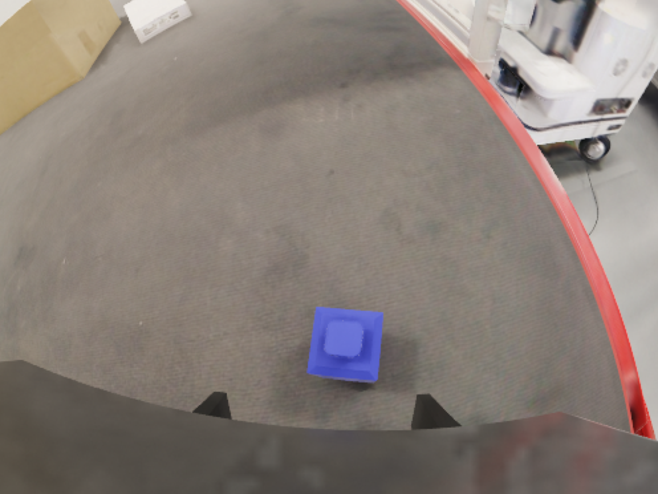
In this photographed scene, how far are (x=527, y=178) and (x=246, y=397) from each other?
0.375 m

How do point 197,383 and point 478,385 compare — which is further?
point 197,383

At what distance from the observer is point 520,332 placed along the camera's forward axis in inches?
10.07

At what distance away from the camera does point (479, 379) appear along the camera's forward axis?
0.803 feet

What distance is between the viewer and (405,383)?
0.253m

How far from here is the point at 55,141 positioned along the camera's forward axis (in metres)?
0.494

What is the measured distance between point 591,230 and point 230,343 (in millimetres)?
1513

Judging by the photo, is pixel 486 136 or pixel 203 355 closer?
pixel 203 355

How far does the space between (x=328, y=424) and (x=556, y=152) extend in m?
1.680

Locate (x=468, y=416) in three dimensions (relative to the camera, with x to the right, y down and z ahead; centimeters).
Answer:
(11.9, 14.3, 23.2)

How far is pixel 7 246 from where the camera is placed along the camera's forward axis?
1.279ft

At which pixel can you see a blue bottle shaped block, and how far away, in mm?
(340, 332), 189 mm

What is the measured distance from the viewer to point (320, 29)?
504 millimetres

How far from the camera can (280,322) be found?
288mm

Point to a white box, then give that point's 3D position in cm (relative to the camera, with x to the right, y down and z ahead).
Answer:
(158, 13), at (-43.0, -59.2, 59.9)

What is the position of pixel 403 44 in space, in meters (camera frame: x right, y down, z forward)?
(0.124, -0.334, 0.457)

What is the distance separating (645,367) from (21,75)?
2.360 metres

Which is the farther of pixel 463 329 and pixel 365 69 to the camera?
pixel 365 69

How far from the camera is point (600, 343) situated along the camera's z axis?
0.774ft
